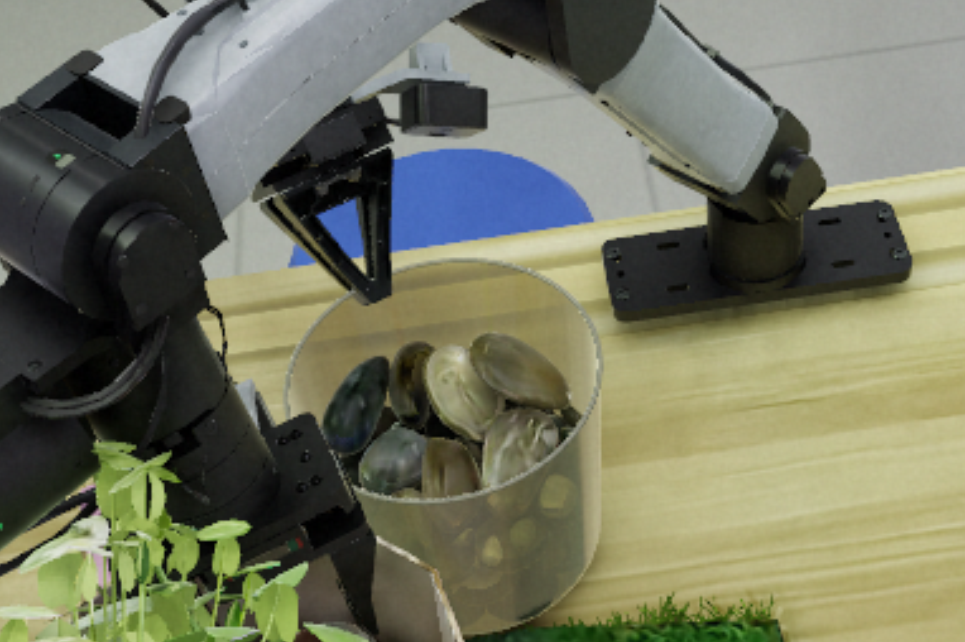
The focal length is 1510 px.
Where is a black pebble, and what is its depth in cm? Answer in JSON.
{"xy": [367, 390], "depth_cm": 84.4}
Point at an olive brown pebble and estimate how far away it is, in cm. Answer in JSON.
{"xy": [491, 357], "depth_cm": 85.3}
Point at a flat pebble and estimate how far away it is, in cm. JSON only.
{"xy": [450, 375], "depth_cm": 85.1}
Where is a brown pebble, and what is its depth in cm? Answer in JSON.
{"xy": [407, 398], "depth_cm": 84.6}
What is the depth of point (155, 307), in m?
0.523
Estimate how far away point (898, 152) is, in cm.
217.9
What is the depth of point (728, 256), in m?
0.975
